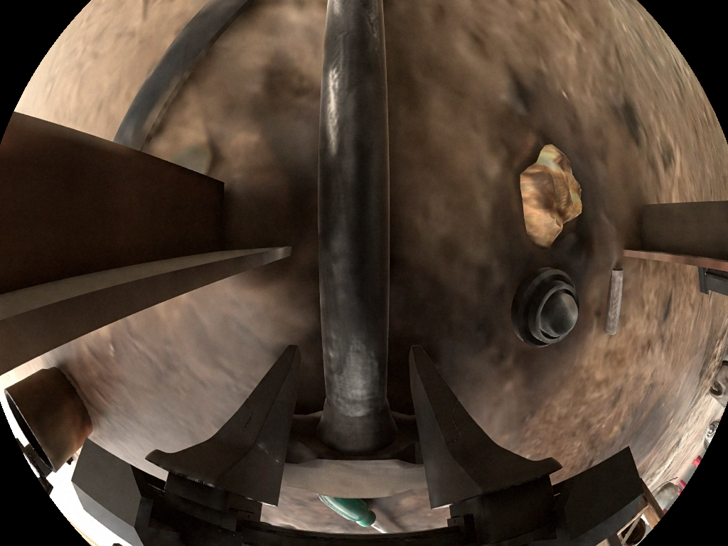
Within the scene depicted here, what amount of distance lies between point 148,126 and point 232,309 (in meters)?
0.113

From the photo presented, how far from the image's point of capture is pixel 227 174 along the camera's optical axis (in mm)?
116

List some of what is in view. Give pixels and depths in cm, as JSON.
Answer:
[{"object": "hammer", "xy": [357, 146], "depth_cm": 8.1}, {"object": "short grey rod", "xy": [613, 316], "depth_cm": 11.6}, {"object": "flat steel bar", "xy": [195, 42], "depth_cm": 8.7}]

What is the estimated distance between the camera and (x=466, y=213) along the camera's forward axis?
0.113m

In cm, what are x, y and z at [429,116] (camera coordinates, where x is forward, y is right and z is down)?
(10.8, 3.1, -7.3)

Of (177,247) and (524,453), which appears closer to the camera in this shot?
(177,247)

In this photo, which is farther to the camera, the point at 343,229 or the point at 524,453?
the point at 524,453

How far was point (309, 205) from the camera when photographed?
11.7 cm

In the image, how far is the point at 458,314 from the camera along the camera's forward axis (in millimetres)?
120

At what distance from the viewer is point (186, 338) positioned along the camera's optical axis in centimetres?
12.4

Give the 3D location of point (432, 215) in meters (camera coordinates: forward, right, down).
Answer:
(0.114, 0.031, -0.026)

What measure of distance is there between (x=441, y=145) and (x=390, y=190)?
0.033m

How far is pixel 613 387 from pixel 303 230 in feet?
0.879

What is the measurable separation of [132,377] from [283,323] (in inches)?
5.47

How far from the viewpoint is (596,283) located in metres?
0.120

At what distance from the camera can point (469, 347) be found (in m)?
0.123

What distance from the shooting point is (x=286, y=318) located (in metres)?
0.116
